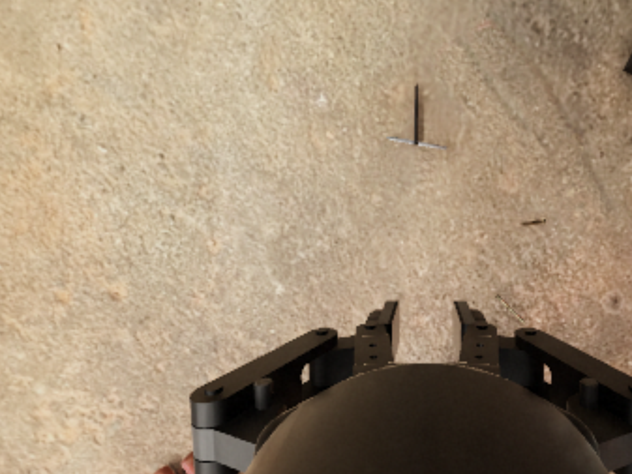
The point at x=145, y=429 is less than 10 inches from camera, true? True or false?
false
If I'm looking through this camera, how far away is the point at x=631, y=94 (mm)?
around 249 millimeters
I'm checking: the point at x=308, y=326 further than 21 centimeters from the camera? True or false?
true
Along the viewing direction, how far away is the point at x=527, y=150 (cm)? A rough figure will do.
around 28 centimeters
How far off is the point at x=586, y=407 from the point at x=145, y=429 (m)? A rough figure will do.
around 0.37 meters
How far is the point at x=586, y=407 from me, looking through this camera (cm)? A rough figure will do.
around 10 centimeters
